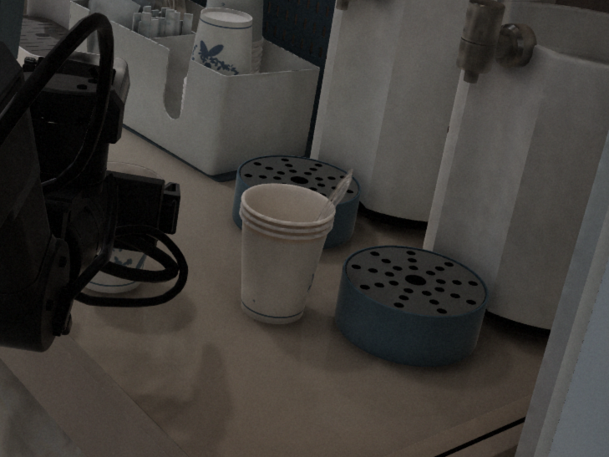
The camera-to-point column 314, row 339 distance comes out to eighty-two centimetres.
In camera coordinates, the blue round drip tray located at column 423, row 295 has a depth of eighty-one centimetres.
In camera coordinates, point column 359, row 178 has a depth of one hundred two centimetres.
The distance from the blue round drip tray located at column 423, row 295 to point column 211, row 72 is thirty-five centimetres.
